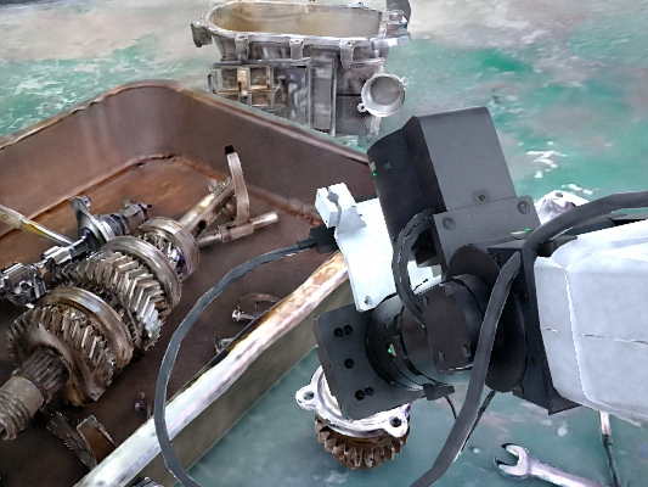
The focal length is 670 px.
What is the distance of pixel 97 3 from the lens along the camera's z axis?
140.8 cm

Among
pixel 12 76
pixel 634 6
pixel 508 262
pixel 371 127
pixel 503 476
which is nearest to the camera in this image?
pixel 508 262

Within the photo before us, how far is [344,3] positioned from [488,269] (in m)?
1.287

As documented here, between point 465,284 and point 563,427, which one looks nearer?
point 465,284

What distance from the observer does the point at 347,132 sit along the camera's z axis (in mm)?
944

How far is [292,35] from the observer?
34.09 inches

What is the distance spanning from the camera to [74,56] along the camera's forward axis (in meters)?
1.188

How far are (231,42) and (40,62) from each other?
471mm

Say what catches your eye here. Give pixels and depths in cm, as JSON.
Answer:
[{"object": "steel gear shaft", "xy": [85, 322], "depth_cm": 54.2}, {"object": "open end wrench", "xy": [564, 480], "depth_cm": 53.4}]

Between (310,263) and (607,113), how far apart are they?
1.902ft

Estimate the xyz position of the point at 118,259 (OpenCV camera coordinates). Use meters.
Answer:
(-0.182, 0.014, 0.593)

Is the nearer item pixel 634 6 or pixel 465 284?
pixel 465 284

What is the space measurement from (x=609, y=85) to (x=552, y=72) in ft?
0.311

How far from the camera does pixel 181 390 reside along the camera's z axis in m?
0.475

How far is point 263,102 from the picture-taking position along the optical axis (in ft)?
3.027

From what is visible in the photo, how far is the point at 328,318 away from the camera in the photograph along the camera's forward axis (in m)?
0.399

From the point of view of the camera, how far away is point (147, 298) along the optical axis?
0.582 m

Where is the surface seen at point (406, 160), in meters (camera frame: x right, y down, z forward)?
(0.040, -0.040, 0.325)
